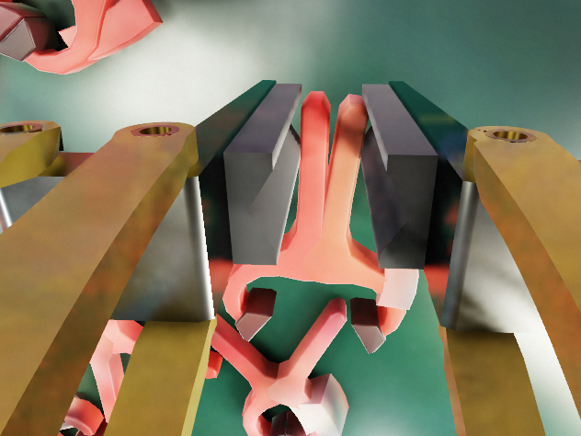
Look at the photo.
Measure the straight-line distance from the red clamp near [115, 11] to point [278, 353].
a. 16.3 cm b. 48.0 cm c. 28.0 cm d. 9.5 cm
a
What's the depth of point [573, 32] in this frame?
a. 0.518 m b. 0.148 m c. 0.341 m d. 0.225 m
b
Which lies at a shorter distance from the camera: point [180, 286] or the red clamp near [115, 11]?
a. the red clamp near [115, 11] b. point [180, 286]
b
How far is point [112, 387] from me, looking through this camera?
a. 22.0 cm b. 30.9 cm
a
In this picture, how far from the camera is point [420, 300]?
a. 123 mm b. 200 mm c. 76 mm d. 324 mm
b
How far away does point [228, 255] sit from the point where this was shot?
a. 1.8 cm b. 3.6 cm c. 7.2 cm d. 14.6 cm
c
